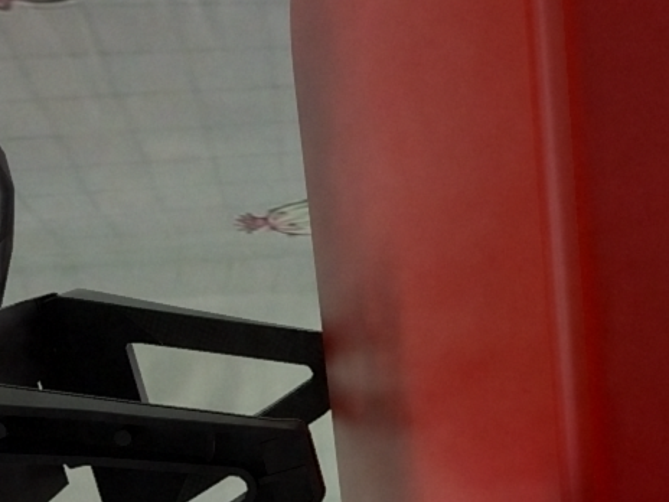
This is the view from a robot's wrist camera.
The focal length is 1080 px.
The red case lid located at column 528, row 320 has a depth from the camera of 10.2 cm.
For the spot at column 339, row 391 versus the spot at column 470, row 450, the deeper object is the spot at column 339, row 391.
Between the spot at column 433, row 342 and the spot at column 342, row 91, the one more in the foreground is the spot at column 433, row 342.
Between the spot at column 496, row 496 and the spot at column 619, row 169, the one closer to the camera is the spot at column 619, row 169.
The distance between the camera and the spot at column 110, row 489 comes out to 28.7 cm.
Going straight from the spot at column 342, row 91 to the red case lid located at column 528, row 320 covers 10.2 cm.
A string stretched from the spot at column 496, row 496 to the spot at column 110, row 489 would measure 18.8 cm.
